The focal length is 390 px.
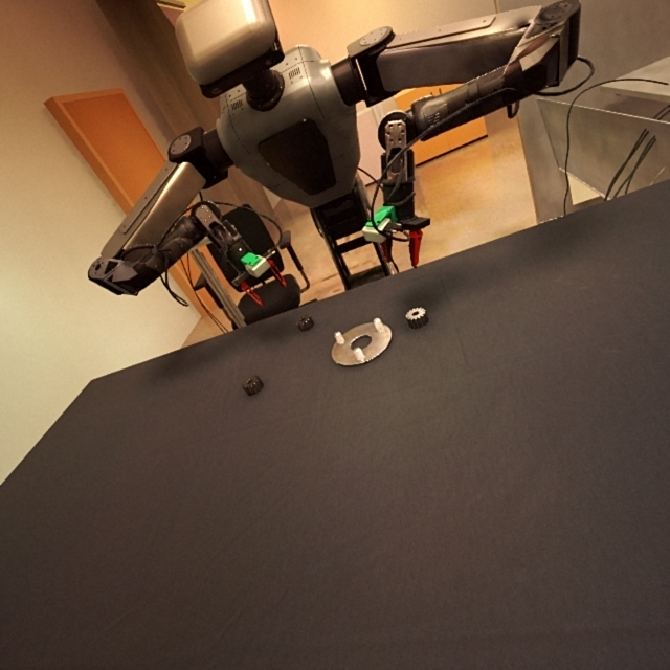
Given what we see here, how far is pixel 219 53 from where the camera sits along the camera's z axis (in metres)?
0.690

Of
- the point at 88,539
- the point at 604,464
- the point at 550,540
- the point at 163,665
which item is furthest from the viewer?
the point at 88,539

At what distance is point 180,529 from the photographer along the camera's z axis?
2.107ft

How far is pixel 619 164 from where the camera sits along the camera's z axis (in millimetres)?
1634

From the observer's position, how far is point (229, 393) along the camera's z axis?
0.911 metres

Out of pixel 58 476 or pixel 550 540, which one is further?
pixel 58 476

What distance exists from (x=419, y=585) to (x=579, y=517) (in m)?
0.188

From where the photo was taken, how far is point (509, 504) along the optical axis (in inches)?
18.01

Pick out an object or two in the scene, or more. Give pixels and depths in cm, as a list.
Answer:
- silver carrier plate (343,359): 81.1 cm

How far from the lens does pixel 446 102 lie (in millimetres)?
616

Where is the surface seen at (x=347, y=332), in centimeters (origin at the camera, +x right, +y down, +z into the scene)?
(2.8, -0.6, 88.9)

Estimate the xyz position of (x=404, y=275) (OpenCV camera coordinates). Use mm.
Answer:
(180, -153, 1003)

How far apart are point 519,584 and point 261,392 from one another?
23.52 inches

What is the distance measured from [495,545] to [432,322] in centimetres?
44.9

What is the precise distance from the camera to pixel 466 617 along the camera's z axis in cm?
39.0

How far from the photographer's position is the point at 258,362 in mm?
968

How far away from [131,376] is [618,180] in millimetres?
2089

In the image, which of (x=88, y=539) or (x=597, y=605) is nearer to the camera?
(x=597, y=605)
